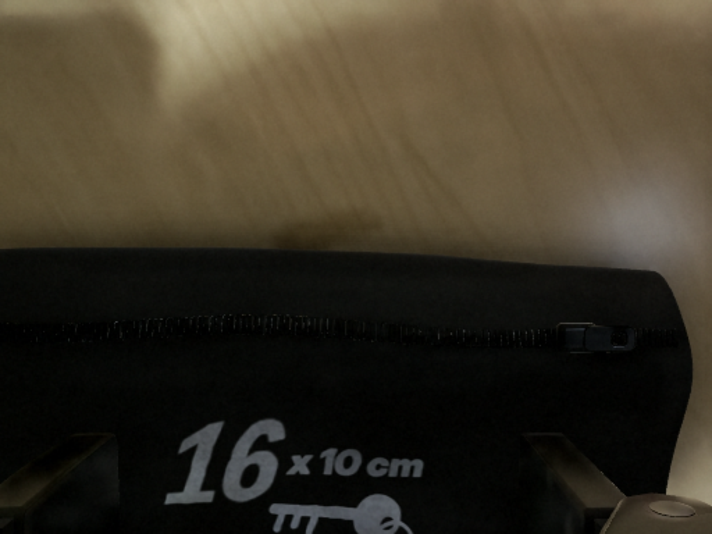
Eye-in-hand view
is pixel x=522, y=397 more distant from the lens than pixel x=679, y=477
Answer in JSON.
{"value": false}
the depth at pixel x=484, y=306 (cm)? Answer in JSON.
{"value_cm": 15.7}
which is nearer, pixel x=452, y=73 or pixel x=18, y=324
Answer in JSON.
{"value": "pixel x=18, y=324"}
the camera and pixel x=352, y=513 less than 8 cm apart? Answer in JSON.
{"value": false}
